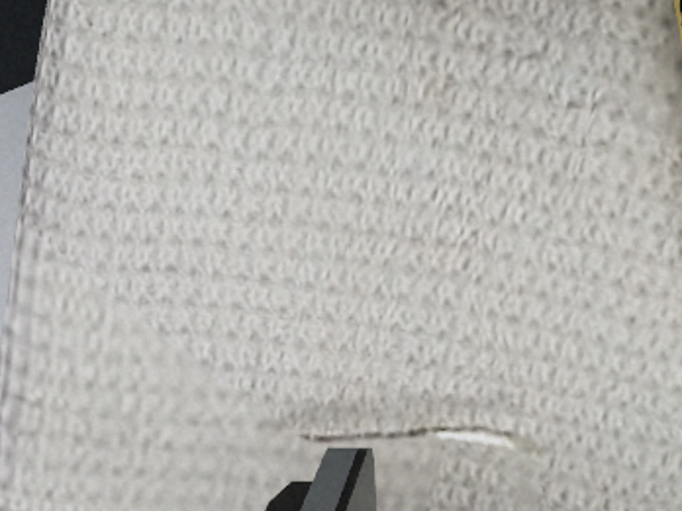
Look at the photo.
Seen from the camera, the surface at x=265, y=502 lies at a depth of 14.8 in.
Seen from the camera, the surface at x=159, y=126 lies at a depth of 12.7 in.
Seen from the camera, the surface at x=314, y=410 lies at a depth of 14.0 in.
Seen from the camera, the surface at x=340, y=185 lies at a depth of 12.6 in.
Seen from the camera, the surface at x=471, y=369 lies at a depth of 13.3 in.
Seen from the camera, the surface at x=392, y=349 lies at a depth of 13.4 in.
